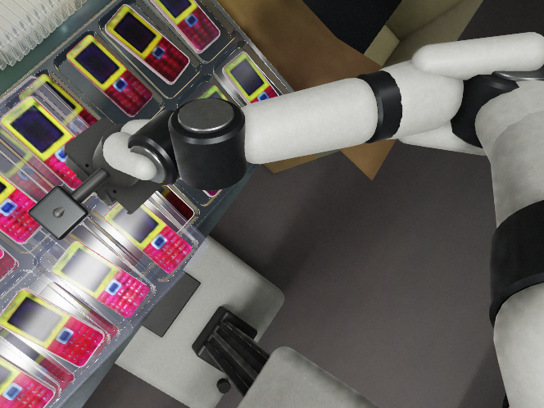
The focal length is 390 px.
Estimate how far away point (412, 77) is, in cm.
34.5
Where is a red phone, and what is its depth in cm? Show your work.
Pixel: (24, 306)
Endpoints: (8, 303), (94, 352)
Apparent size = sqrt((94 - 8)^2 + (352 - 303)^2) = 99 px
True size ≈ 12.4 cm
Distance from the camera = focal length * true size / apparent size = 390 * 12.4 / 99 = 48.8 cm
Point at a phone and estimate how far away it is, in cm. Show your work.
Pixel: (113, 80)
Endpoints: (97, 88), (121, 63)
Apparent size = sqrt((121 - 97)^2 + (88 - 63)^2) = 35 px
True size ≈ 5.2 cm
Distance from the camera = focal length * true size / apparent size = 390 * 5.2 / 35 = 57.9 cm
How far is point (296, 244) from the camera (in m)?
1.54
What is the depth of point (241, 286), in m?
1.25
